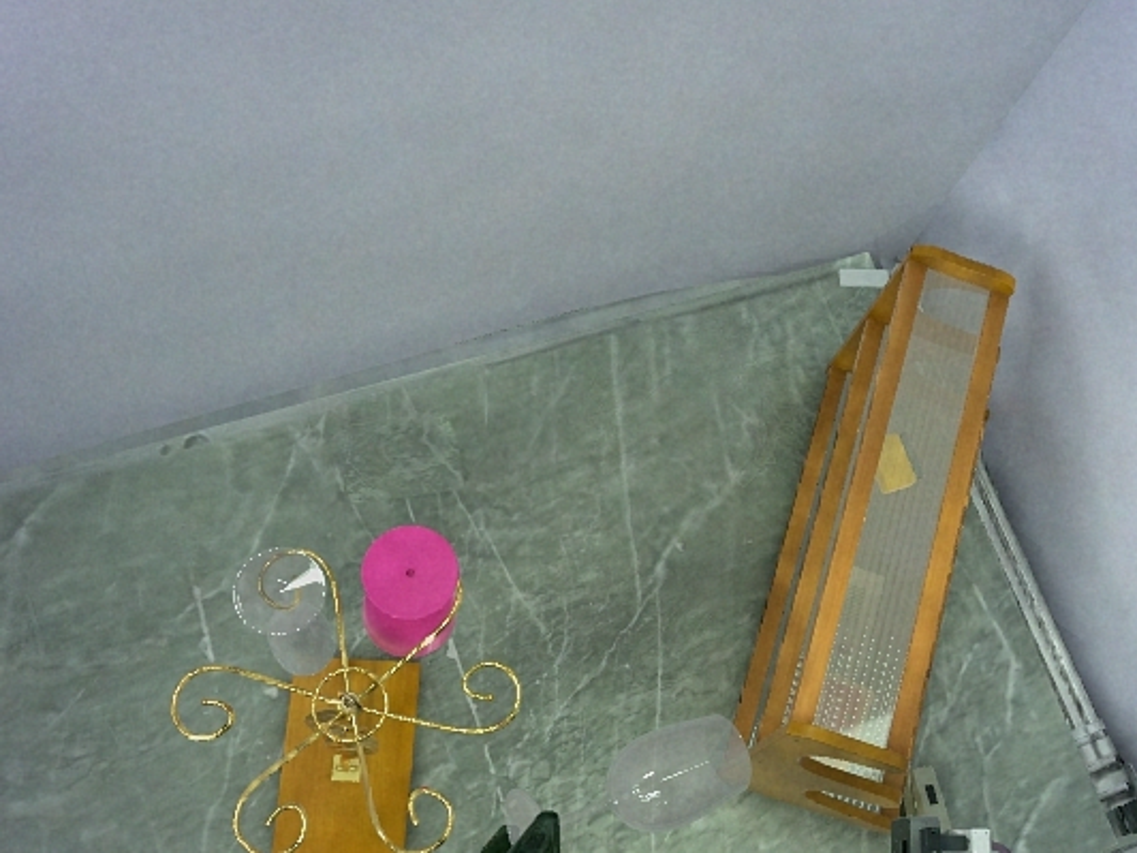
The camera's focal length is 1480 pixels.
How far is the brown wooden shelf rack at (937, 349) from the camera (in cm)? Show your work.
Physical span ≈ 55.9 cm
Opposite edges: (806, 810), (934, 246)
Apparent span = sqrt((934 - 806)^2 + (810 - 246)^2) = 578 px
Depth = focal length * physical span / apparent span = 1480 * 55.9 / 578 = 143.1 cm
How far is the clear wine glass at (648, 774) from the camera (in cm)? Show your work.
Physical span ≈ 7.0 cm
Opposite edges: (636, 737), (668, 831)
Apparent span = sqrt((668 - 636)^2 + (831 - 737)^2) = 99 px
Depth = focal length * physical span / apparent span = 1480 * 7.0 / 99 = 104.6 cm
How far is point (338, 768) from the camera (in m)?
1.399
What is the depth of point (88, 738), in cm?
138.6
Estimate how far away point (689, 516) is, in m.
1.579
